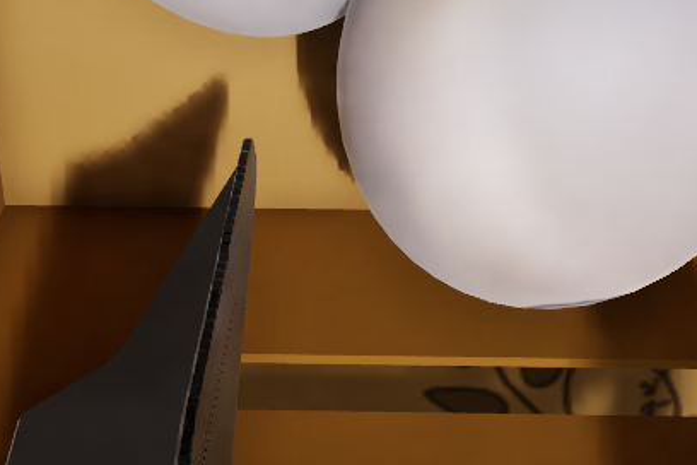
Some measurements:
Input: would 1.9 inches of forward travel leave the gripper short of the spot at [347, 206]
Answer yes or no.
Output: No.
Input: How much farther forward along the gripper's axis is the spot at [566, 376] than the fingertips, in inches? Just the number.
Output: 0.6
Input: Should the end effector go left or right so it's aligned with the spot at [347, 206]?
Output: left
